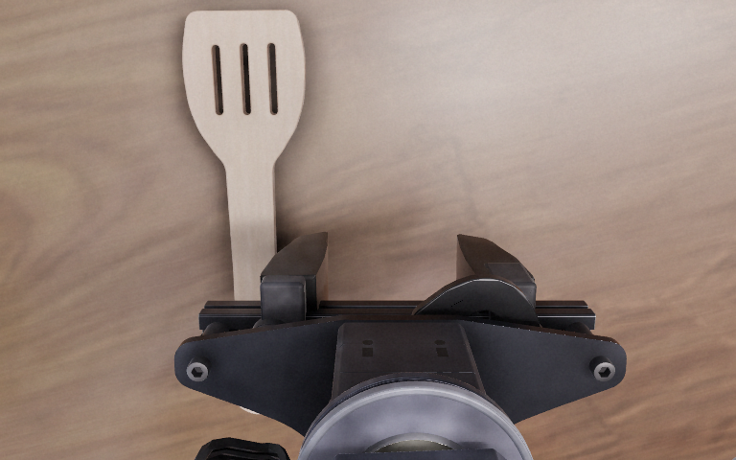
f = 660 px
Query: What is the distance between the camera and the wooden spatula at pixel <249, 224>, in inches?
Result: About 9.7 in.
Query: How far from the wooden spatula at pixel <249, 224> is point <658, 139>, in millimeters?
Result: About 158 mm.
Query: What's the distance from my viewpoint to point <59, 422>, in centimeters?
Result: About 27.3 cm.
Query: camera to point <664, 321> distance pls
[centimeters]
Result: About 27.2 cm.
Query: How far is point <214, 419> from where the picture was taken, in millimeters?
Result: About 275 mm.
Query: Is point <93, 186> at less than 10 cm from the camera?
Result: No.
